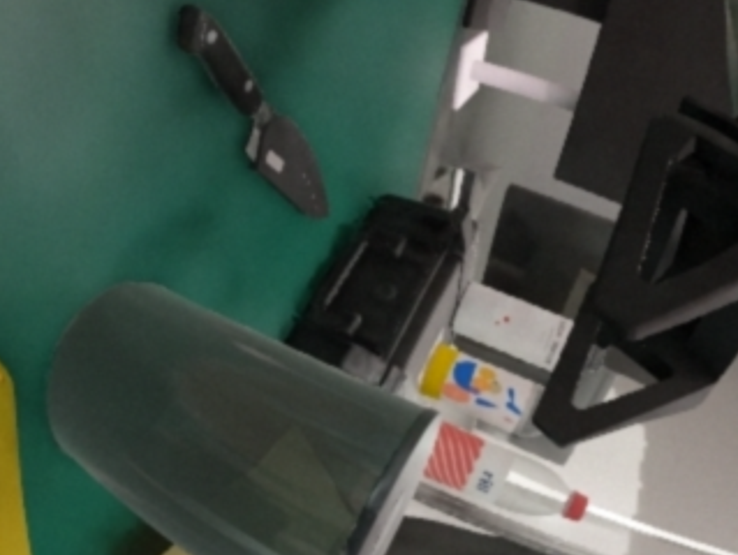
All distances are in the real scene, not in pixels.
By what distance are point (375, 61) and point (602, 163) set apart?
0.367 m

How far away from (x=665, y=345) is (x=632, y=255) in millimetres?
82

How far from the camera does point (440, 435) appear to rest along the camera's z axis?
503 mm

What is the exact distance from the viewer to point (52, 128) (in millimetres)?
192

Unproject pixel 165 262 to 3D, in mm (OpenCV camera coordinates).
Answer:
(-125, -9, 299)

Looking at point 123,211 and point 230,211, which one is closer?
point 123,211

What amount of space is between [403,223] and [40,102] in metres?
0.403

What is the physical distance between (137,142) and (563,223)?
0.689 m

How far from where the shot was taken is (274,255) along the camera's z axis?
0.420 meters

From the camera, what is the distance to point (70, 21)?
0.176 m

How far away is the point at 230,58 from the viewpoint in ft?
0.840

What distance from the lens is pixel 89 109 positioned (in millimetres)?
206

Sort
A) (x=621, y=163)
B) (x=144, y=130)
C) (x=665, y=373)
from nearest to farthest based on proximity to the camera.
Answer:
1. (x=665, y=373)
2. (x=144, y=130)
3. (x=621, y=163)

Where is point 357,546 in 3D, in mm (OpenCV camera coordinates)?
(-6, 101, 175)

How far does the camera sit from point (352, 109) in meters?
0.446

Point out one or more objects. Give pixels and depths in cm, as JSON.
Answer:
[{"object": "knife", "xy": [297, 186], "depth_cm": 39.6}, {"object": "dark grey cylinder", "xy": [278, 484], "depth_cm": 19.2}, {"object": "clear plastic bottle", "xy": [463, 472], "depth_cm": 48.3}]

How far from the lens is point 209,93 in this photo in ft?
0.908

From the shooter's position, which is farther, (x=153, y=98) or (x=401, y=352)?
(x=401, y=352)
